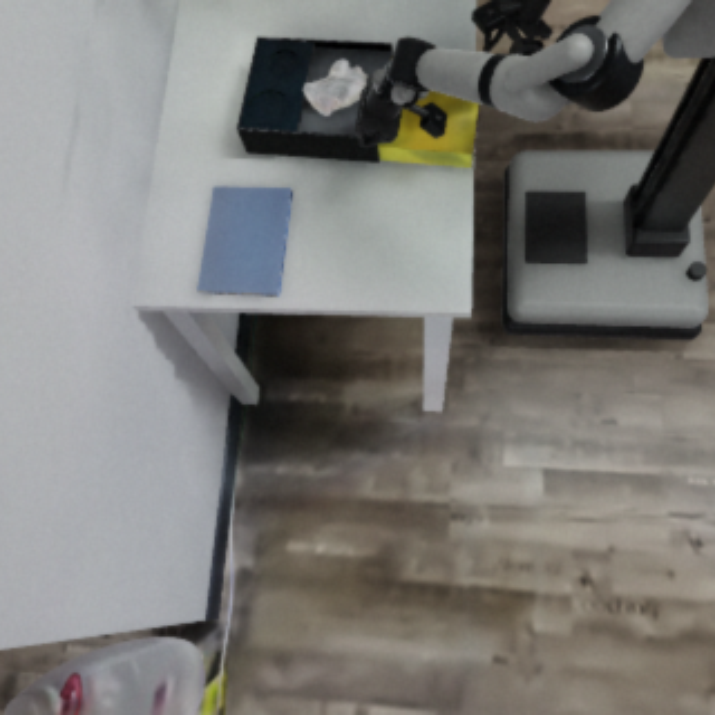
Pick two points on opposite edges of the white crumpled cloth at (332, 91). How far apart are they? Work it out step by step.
Physical size ≈ 10.6 cm
Edge pixels: (313, 105), (361, 71)
Size in pixels = √((361 - 313)² + (105 - 71)²) = 59 px
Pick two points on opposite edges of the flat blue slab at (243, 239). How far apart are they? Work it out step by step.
Physical size ≈ 14.9 cm
Edge pixels: (205, 235), (285, 245)
Size in pixels = √((285 - 205)² + (245 - 235)²) = 81 px
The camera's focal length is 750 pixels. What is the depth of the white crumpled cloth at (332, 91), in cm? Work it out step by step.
Distance = focal length · physical size / size in pixels = 750 · 10.6 / 59 = 134.7 cm
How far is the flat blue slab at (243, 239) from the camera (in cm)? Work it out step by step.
Distance = focal length · physical size / size in pixels = 750 · 14.9 / 81 = 138.0 cm
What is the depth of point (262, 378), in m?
2.074
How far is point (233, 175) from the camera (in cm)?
140.3
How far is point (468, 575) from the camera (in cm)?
185.8
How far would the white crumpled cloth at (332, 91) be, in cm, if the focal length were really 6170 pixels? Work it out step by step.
Distance = focal length · physical size / size in pixels = 6170 · 10.6 / 59 = 1108.5 cm
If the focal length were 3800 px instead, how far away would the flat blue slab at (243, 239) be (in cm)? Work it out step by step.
Distance = focal length · physical size / size in pixels = 3800 · 14.9 / 81 = 699.0 cm
